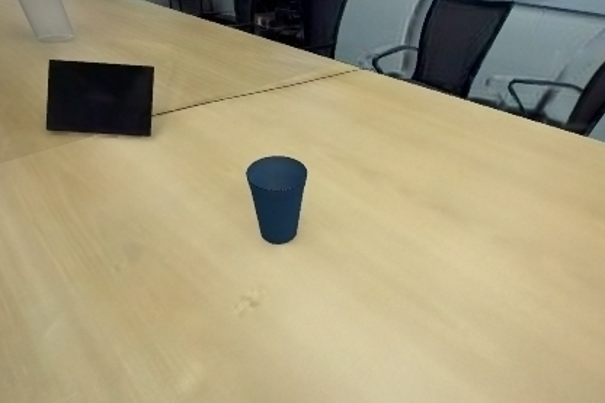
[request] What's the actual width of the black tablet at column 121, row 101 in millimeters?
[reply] Approximately 162mm.
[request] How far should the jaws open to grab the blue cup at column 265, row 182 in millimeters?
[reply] Approximately 69mm.
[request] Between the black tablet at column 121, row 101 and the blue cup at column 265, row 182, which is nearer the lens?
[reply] The blue cup.
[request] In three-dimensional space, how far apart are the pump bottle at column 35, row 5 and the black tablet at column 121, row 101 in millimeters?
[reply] Approximately 904mm.
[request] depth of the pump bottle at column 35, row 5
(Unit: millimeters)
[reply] Approximately 1164mm.
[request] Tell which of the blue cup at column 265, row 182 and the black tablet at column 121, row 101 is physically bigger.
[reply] The black tablet.
